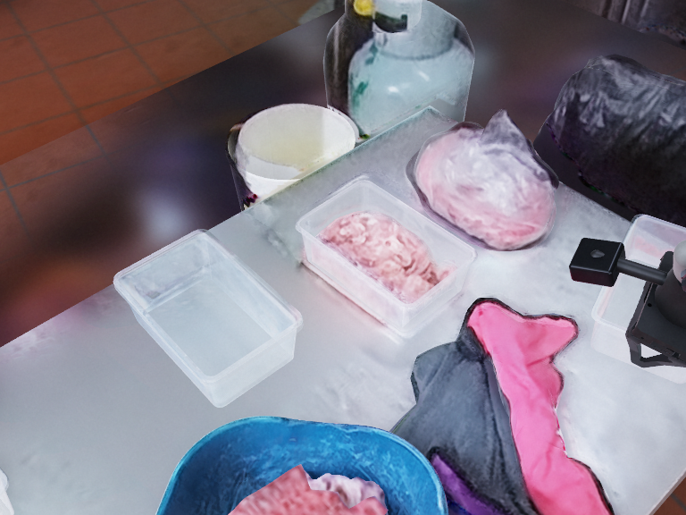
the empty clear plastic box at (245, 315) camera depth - 87.1 cm.
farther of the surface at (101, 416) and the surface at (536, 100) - The surface at (536, 100).
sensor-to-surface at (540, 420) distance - 73.1 cm.
